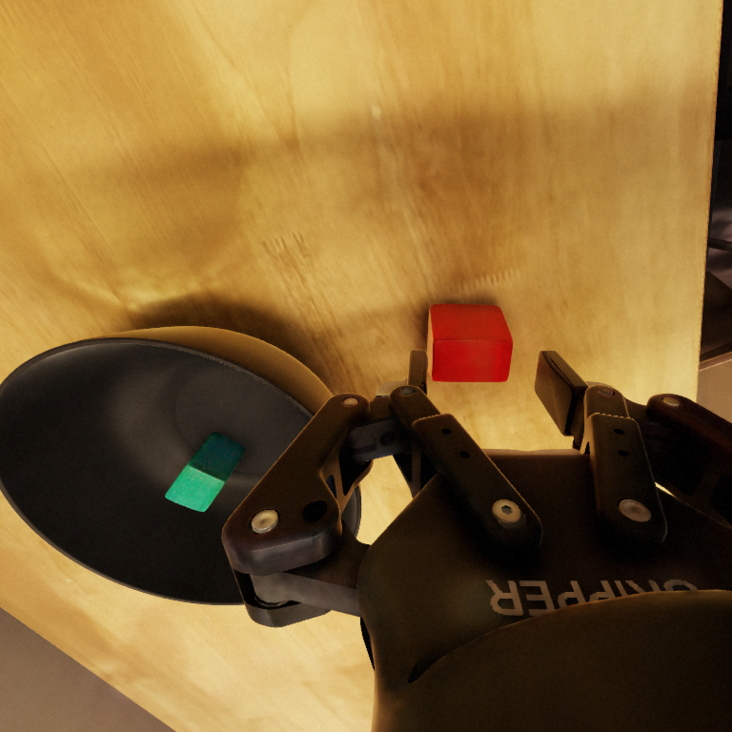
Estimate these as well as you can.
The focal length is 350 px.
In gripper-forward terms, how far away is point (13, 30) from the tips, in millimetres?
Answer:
About 40mm.
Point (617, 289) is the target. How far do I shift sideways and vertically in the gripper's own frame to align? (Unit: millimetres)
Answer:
Shift 81mm right and 27mm up.
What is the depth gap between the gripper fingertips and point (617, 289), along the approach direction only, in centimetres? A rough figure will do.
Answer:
4cm along the approach axis.
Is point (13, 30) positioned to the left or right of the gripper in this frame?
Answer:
The answer is left.
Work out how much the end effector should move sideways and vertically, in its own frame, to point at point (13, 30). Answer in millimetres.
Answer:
You'd move 196mm left and 135mm up.
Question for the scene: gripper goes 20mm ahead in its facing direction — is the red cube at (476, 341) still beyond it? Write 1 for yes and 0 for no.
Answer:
0
